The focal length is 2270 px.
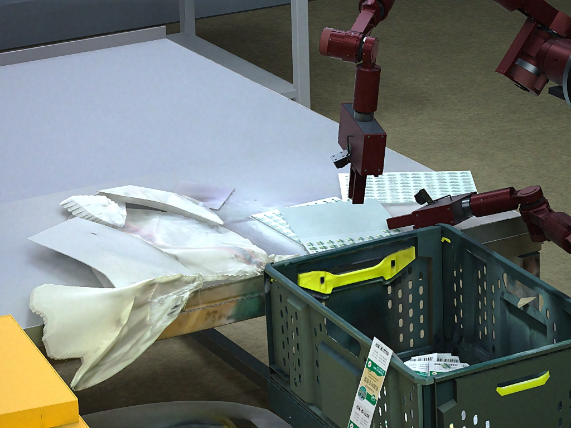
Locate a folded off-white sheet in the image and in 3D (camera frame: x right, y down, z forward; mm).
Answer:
(183, 205), at (-210, -17, 4680)

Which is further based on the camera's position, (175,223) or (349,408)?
(175,223)

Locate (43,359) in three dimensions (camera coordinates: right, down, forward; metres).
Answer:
(-0.395, 0.237, 3.703)

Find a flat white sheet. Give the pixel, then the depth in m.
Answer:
(118,266), 4.325 m

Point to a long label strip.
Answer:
(366,389)

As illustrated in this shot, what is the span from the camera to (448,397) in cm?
371.7

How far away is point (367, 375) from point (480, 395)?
0.653 ft

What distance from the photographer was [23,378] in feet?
11.914

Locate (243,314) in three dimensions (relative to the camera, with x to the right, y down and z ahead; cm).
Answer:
(-7.9, 19.1, 431.0)

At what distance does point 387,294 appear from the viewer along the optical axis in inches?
169.88

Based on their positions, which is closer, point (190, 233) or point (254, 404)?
point (190, 233)

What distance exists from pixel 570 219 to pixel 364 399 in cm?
69.2

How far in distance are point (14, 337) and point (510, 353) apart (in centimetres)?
96.0

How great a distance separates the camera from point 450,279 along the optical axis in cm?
432.5

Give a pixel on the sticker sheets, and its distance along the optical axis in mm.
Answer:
(271, 217), 4689 mm

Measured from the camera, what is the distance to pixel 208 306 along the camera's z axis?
4.260m

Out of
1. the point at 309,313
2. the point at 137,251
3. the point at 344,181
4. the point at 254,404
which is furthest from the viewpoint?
the point at 254,404

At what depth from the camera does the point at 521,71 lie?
462.2 centimetres

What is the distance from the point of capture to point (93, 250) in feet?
14.483

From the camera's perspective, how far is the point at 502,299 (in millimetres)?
4164

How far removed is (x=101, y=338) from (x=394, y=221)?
773 mm
